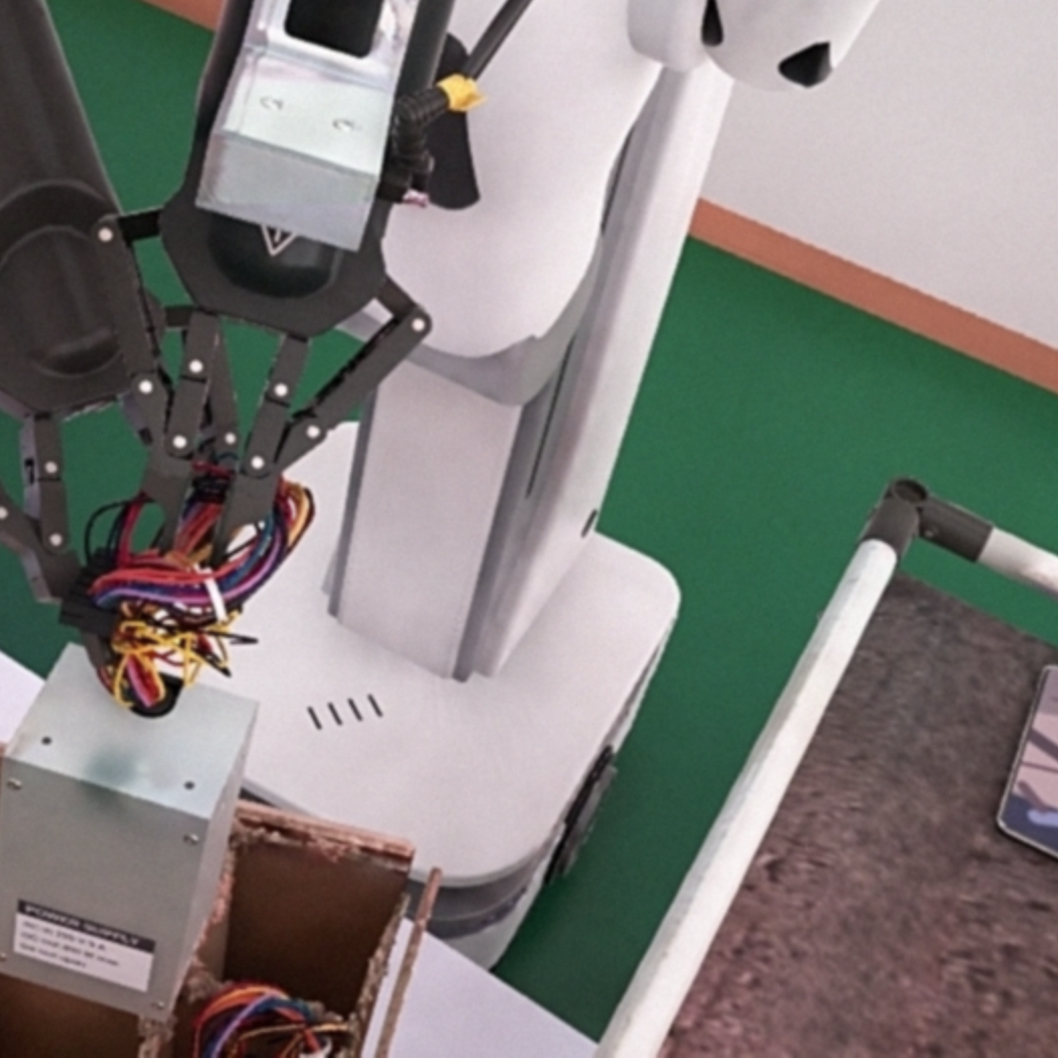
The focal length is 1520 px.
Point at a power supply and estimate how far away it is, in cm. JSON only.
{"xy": [140, 748], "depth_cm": 60.1}
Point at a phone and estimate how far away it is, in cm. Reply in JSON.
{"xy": [1052, 770], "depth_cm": 105.5}
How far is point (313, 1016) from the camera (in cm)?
75.0
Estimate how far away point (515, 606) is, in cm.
161.3
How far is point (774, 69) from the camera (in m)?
0.849
